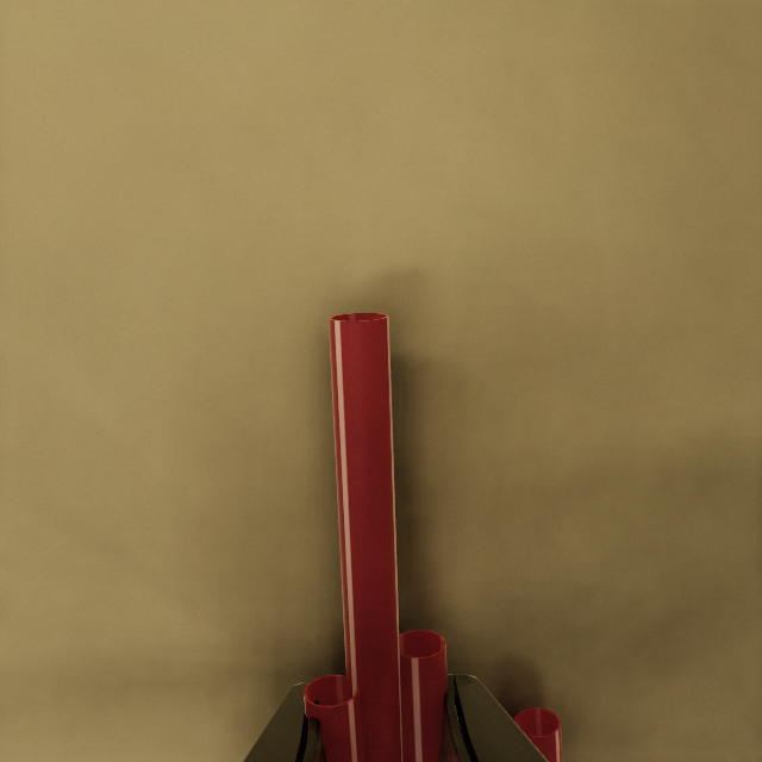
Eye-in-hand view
- If I wanted my jaws lined up with the spot at pixel (182, 268), how far would I slide sideways?
- Left by 2.3 centimetres
- Where's the spot at pixel (200, 193) relative to the claw, left or right?
- Left
- is it lined up with the spot at pixel (105, 741) within 3 centimetres or not
- No
- As viewed from the wrist camera, by how much is the spot at pixel (200, 193) above or below the gripper's line?
- Up by 6.3 centimetres
- Is the spot at pixel (200, 193) still farther away than 4.1 centimetres along the line the tool tip is pointing?
- No
- In the wrist image, what vertical offset does the spot at pixel (182, 268) have from the end effector's pointing axis?
- Up by 5.5 centimetres
